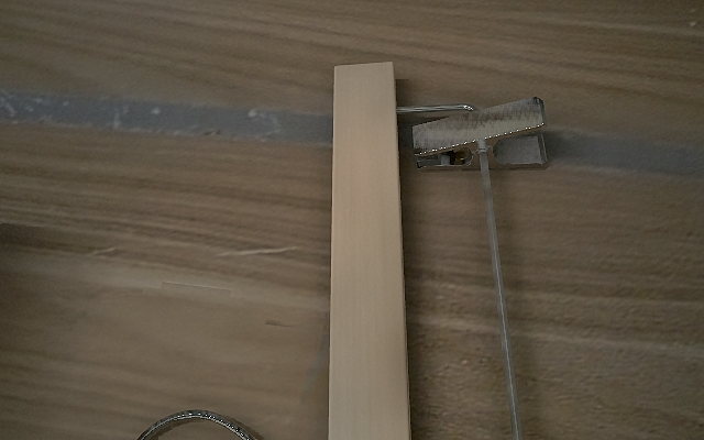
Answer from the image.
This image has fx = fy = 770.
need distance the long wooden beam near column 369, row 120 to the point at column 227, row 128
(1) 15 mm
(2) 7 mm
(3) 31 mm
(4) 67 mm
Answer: 4
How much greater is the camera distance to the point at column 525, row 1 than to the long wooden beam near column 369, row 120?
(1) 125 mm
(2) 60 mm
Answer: 2
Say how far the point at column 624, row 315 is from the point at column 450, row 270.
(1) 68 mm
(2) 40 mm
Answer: 1
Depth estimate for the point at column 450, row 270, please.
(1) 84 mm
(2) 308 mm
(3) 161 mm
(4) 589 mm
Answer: 2
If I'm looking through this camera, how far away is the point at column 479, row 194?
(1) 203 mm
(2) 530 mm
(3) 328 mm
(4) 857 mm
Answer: 3
